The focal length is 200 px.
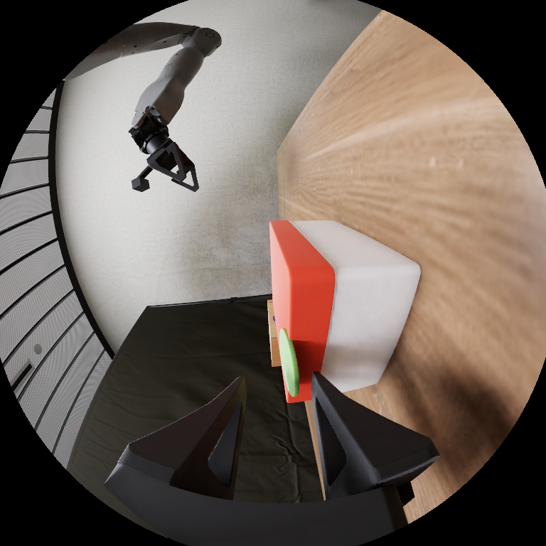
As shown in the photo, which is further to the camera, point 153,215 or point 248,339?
point 153,215

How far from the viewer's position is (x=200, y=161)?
0.779 m

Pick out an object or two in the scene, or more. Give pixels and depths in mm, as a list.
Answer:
- green disc [285, 343]: 106 mm

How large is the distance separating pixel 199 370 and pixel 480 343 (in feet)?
2.434

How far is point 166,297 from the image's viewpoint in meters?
1.072

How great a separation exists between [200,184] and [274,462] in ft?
3.537

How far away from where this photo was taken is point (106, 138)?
0.631 meters

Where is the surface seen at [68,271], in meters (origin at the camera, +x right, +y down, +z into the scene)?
(-1.488, -0.013, 0.876)

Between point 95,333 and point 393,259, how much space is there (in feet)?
6.279

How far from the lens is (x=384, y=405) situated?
12.0cm

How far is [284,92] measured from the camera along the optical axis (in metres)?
0.650

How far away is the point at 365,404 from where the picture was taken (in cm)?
15.1

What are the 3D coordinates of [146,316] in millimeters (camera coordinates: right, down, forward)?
(-714, 242, 930)

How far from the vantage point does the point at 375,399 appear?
0.135 m

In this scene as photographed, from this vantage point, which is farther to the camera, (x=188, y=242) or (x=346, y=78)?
(x=188, y=242)

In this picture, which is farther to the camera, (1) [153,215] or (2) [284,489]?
(1) [153,215]

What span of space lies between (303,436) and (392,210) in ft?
1.785

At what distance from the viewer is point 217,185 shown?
83.6 centimetres
